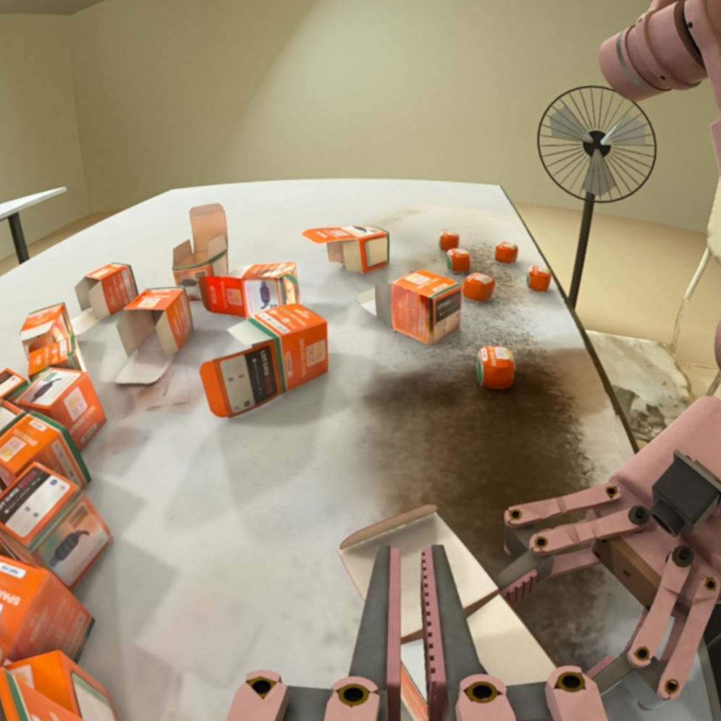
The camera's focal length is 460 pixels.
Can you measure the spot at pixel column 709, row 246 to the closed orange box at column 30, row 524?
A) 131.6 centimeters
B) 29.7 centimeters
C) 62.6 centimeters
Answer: A)
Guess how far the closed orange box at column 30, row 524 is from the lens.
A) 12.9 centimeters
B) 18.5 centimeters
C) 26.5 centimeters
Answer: B)
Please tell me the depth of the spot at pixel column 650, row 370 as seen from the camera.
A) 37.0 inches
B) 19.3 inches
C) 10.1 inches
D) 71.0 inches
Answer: A)
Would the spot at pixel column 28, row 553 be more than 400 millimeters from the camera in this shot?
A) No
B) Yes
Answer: A)
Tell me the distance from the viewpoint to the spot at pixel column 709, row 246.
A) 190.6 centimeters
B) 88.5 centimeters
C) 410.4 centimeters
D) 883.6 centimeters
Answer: B)
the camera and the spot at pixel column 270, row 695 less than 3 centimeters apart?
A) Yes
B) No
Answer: B)
